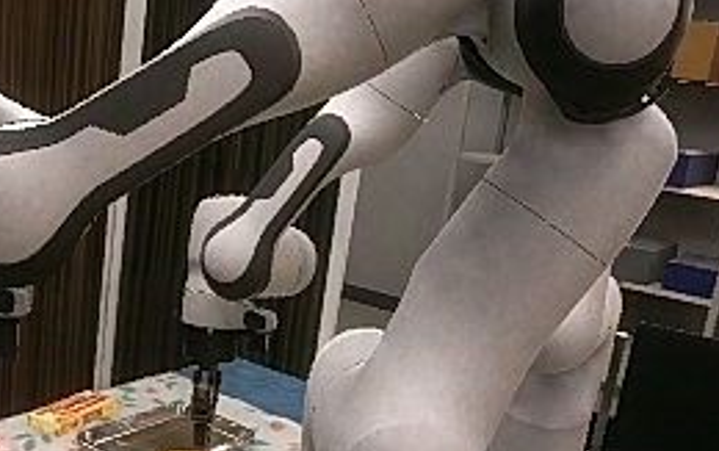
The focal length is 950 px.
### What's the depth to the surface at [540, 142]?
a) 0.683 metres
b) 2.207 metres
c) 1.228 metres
a)

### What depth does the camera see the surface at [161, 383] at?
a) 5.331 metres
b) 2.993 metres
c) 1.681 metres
c)

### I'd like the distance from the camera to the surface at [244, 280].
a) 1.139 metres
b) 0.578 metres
a)

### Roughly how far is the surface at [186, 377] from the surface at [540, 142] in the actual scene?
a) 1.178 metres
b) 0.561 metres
a)

